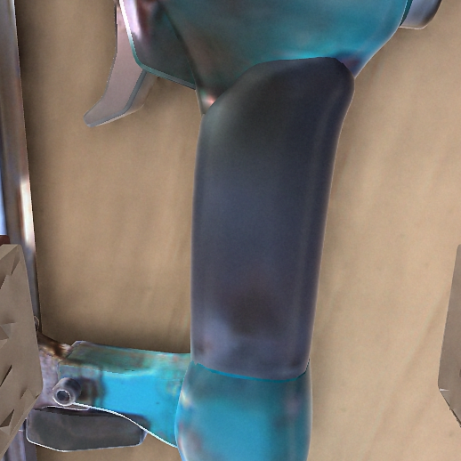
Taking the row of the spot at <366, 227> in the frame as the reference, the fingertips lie below it.
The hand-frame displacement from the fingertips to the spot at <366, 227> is 4.0 cm to the right, 2.0 cm down and 9.8 cm forward.
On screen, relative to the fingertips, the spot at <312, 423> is lower.
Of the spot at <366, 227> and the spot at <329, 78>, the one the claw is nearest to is the spot at <329, 78>.
